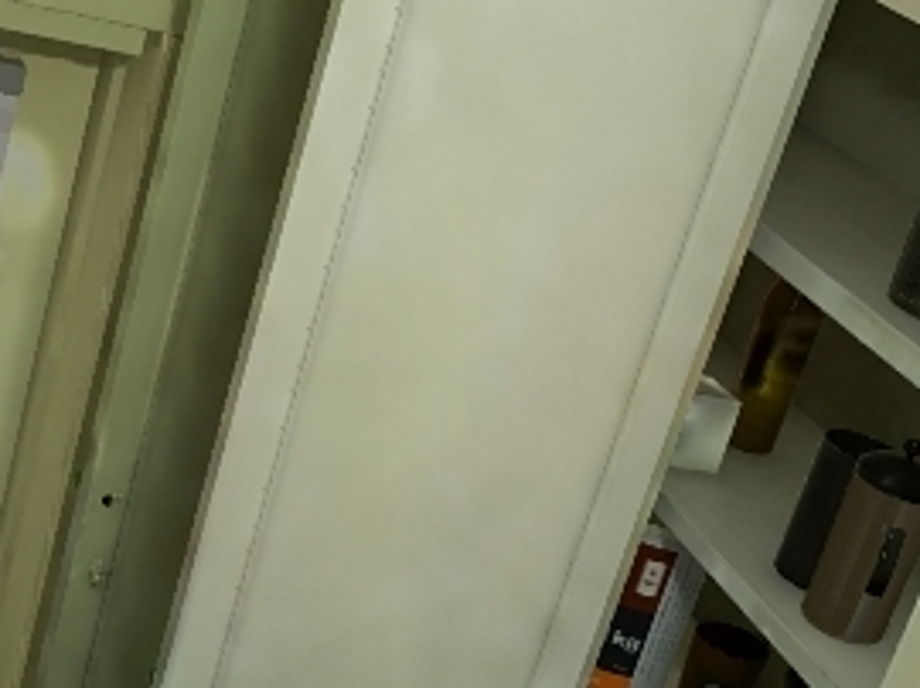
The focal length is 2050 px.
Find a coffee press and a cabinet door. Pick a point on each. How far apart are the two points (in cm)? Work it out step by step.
Coffee press: pixel (846, 573), depth ≈ 164.0 cm
Cabinet door: pixel (591, 229), depth ≈ 164.4 cm
Offset in the image plane ≈ 34.3 cm
Depth offset = 164.4 − 164.0 = 0.4 cm
Distance = √(offset in the image plane² + depth offset²) = √(34.3² + 0.4²) = 34.3 cm
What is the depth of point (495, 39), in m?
1.524
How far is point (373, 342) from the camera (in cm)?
161.1
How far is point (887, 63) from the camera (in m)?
2.098
